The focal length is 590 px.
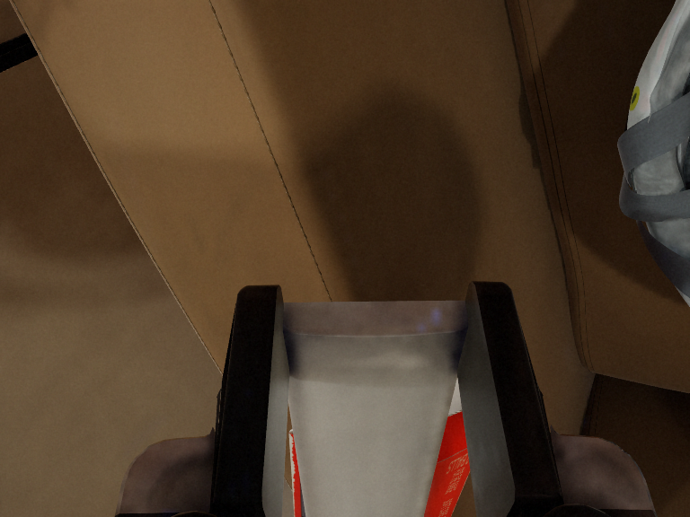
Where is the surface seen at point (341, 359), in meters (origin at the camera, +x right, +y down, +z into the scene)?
(-0.001, 0.018, 0.104)

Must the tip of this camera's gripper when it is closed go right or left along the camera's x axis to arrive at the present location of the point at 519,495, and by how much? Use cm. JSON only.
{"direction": "right", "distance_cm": 1.7}

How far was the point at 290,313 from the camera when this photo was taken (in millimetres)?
103

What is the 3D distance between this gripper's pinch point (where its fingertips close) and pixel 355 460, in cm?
4.5

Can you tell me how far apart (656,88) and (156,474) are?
0.232 metres

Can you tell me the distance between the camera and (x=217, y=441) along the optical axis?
0.262ft

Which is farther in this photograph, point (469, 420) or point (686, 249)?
point (686, 249)

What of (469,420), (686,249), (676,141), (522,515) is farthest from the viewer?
(686,249)

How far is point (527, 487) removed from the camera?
2.90 inches

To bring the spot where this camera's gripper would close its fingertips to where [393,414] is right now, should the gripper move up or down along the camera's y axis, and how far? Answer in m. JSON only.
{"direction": "down", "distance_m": 0.021}

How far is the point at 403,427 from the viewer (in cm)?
12.3

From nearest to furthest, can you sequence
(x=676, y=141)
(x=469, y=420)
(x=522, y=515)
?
(x=522, y=515)
(x=469, y=420)
(x=676, y=141)

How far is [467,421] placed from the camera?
0.100m

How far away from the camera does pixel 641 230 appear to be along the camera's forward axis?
11.49 inches

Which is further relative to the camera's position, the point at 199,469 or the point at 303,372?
the point at 303,372

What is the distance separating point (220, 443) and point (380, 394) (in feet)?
0.137

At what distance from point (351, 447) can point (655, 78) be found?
192mm

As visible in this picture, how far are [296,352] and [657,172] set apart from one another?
20.9cm

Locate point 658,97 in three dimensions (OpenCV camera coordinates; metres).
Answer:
(0.123, -0.063, 0.233)

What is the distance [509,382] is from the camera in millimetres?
84

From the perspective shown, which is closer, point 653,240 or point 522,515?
point 522,515

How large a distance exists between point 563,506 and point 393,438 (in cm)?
5.9

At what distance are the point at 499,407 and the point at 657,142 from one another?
19.6cm

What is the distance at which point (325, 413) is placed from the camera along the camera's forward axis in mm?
119

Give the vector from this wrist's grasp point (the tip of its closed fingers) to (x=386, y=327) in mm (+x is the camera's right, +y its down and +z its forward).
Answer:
(2, 1, -6)

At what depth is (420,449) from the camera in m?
0.131

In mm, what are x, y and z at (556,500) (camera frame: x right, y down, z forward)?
(26, 30, 74)
